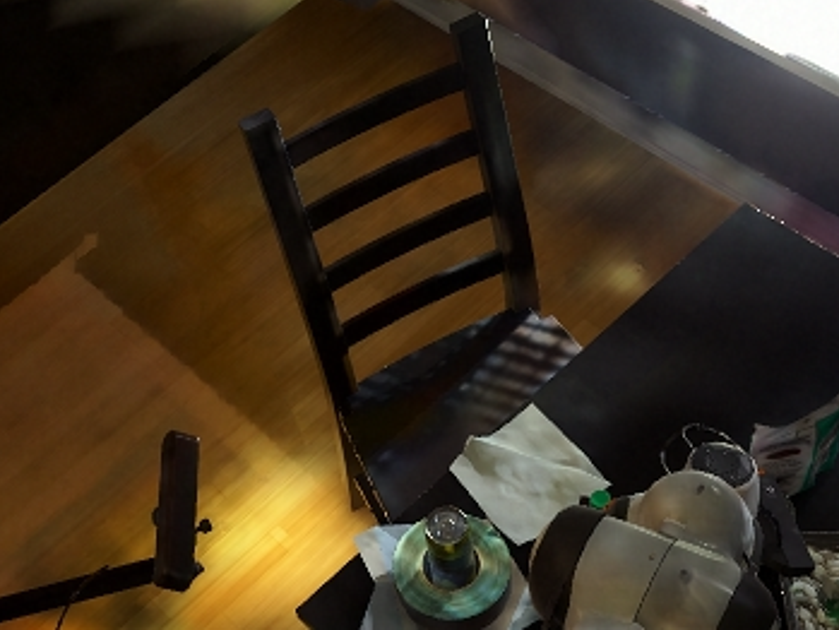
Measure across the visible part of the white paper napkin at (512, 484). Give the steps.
True span ~ 16.1 cm
Edge pixels: (482, 509), (569, 440)
Span in pixels = sqrt((569 - 482)**2 + (509 - 440)**2) = 111 px
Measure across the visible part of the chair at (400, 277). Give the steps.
True span ~ 41.8 cm
Edge pixels: (298, 307), (531, 240)
Span in pixels = sqrt((531 - 298)**2 + (307 - 240)**2) = 242 px
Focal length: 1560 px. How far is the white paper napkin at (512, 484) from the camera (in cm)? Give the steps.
Depth = focal length * true span / span in pixels = 1560 * 16.1 / 111 = 226.3 cm
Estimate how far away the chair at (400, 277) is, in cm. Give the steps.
Depth = focal length * true span / span in pixels = 1560 * 41.8 / 242 = 269.5 cm
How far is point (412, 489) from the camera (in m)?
2.515
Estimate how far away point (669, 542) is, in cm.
137.1
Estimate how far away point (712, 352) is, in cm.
224.9
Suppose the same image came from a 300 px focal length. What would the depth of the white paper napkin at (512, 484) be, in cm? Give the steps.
Depth = focal length * true span / span in pixels = 300 * 16.1 / 111 = 43.5 cm
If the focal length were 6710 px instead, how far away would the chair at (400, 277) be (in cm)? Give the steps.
Depth = focal length * true span / span in pixels = 6710 * 41.8 / 242 = 1159.0 cm
